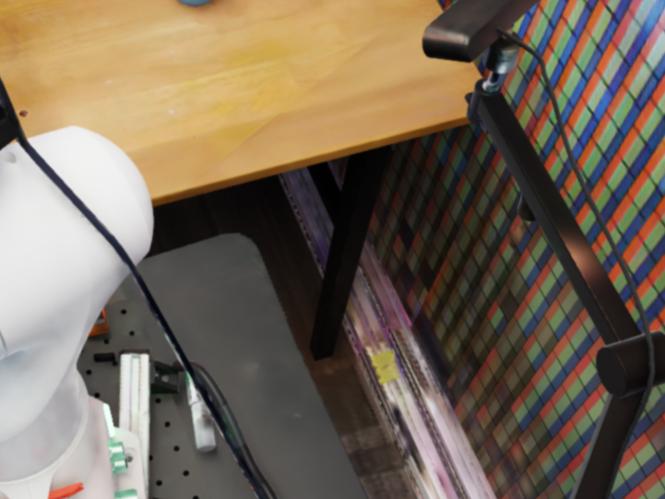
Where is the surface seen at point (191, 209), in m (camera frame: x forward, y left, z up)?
(1.992, 0.266, 0.075)

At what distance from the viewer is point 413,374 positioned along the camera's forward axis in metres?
1.75

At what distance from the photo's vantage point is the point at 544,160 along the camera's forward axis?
4.266ft

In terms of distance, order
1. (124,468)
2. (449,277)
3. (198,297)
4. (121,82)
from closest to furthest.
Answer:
(124,468) < (198,297) < (121,82) < (449,277)

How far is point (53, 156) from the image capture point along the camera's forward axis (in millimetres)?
612

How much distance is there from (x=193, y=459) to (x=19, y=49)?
1.786 feet

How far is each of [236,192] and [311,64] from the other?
800 millimetres

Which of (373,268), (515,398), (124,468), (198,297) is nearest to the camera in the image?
(124,468)

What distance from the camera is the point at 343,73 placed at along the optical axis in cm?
124.5

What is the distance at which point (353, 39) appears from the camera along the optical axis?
4.183 ft

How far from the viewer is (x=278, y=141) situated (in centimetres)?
118.1

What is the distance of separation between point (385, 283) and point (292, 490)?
908 mm

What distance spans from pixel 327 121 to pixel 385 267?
0.67 m

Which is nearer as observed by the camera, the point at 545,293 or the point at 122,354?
the point at 122,354

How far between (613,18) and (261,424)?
1.818 ft

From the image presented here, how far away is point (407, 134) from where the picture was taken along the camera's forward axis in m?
1.21

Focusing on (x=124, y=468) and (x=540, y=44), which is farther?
(x=540, y=44)

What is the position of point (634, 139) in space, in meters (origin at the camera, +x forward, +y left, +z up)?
(1.133, -0.317, 0.115)

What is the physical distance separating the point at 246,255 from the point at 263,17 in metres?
0.34

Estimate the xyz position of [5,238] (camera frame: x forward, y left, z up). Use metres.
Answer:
(0.582, 0.181, 0.006)

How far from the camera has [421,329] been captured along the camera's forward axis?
5.774 feet

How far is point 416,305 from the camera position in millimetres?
1755
